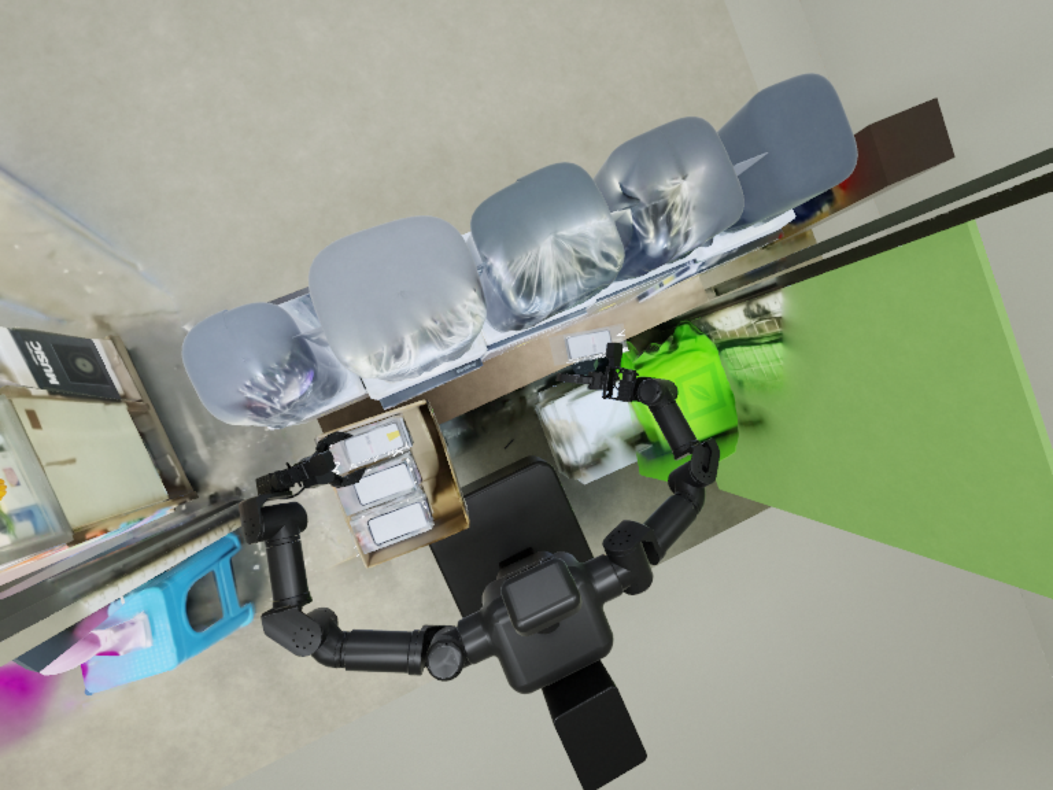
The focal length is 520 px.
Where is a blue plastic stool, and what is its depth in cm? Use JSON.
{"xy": [166, 634], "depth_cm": 171.7}
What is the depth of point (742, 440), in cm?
215.3
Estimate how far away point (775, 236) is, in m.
1.492
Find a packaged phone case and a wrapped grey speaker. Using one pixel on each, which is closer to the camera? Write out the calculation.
Packaged phone case: pixel (391, 524), depth ≈ 145.1 cm
Wrapped grey speaker: pixel (564, 221), depth ≈ 98.8 cm
Comparison: 98.8 < 145.1
Closer: wrapped grey speaker
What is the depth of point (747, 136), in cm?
111.4
